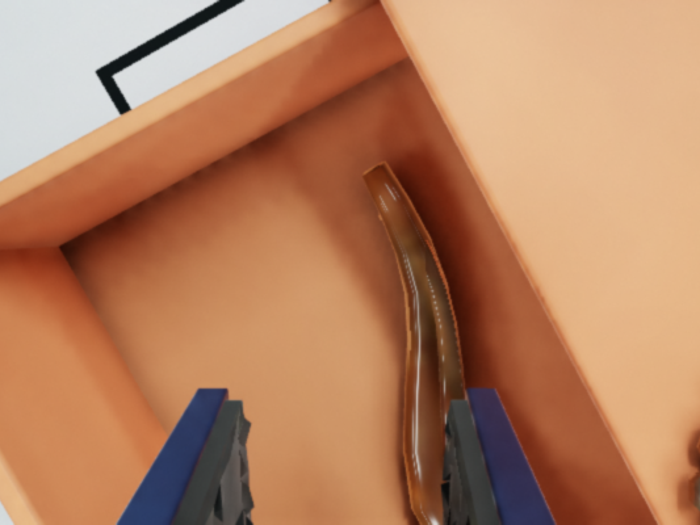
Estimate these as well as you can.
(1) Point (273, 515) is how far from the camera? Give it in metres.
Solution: 0.176
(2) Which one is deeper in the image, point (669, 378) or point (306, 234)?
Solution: point (306, 234)
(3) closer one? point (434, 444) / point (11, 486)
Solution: point (11, 486)
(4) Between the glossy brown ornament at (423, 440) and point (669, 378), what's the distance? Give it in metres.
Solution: 0.071
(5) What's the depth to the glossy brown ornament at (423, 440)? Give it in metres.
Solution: 0.162
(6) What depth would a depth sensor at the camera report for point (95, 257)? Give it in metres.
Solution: 0.173
